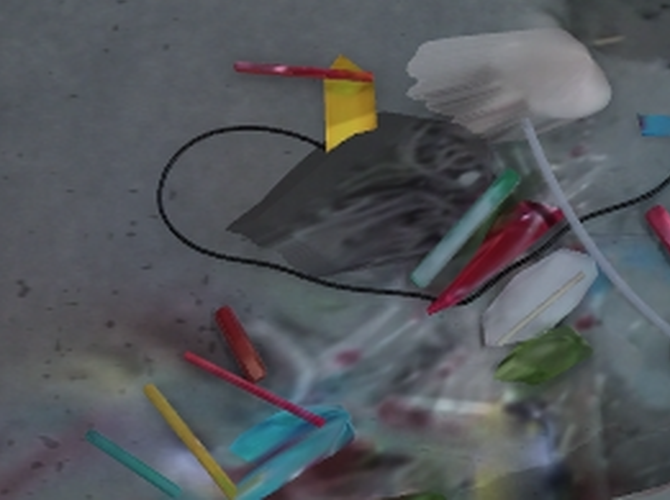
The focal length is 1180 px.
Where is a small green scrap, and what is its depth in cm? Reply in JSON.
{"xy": [558, 350], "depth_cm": 83.2}
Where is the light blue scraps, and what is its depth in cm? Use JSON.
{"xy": [293, 442], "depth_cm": 83.2}
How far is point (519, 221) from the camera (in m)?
0.87
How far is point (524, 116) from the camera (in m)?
0.89
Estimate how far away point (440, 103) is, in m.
0.92
